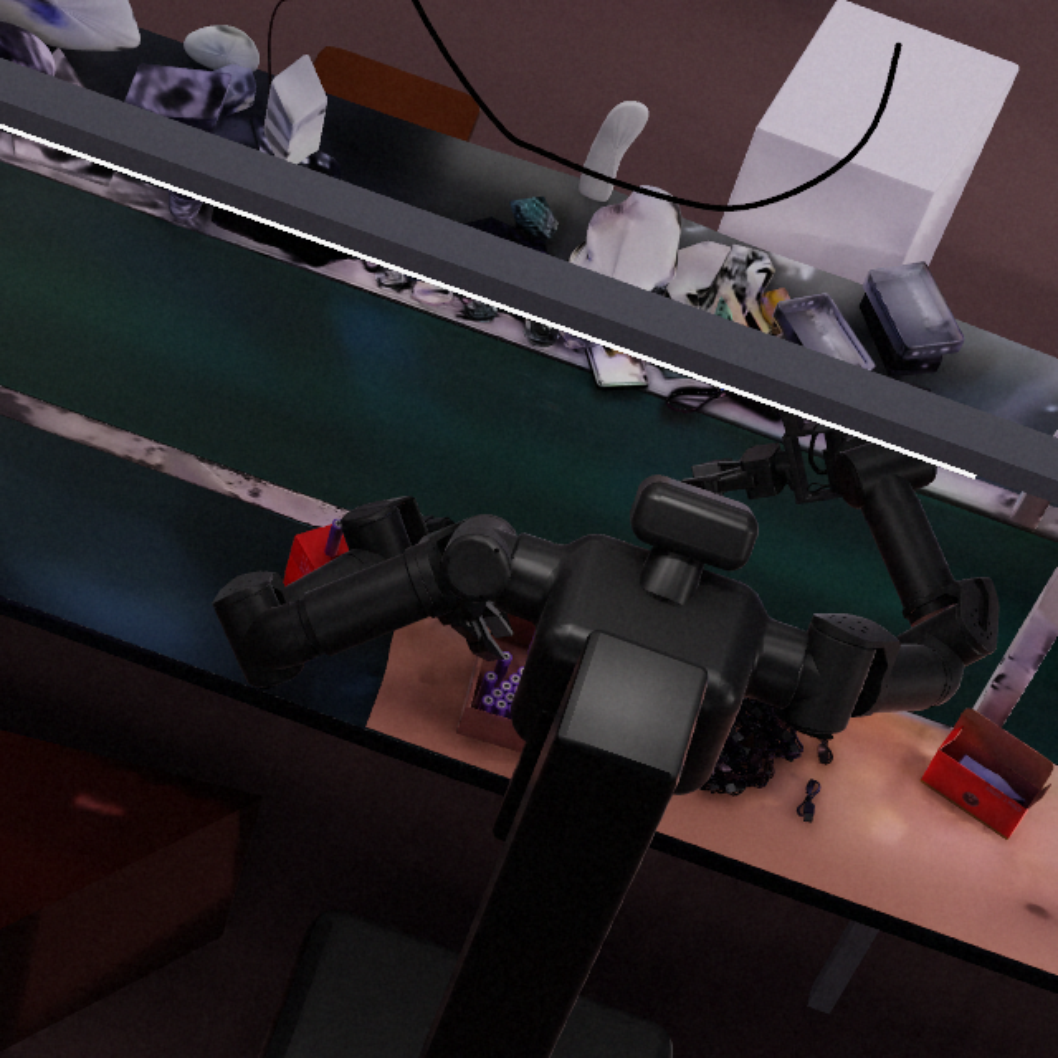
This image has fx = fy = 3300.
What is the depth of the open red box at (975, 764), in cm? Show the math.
Real size ≈ 15.1 cm
Opposite edges: (942, 742), (1034, 804)
Size in the image = √((1034 − 942)² + (804 − 742)²) = 111 px
Depth = focal length × real size ÷ size in the image = 3300 × 15.1 ÷ 111 = 448.9 cm
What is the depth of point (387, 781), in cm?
532.3
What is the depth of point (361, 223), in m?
3.549
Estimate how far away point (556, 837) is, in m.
3.844
